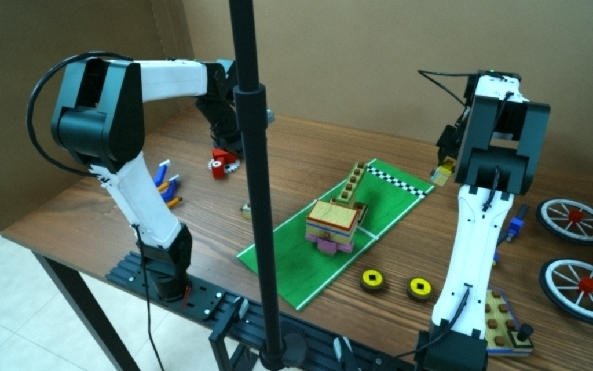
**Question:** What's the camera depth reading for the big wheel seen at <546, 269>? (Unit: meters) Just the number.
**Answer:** 0.715

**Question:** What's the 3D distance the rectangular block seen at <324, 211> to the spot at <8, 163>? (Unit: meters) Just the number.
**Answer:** 0.766

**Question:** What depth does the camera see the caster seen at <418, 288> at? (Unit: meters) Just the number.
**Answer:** 0.734

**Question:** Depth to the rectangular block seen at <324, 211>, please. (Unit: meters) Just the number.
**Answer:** 0.779

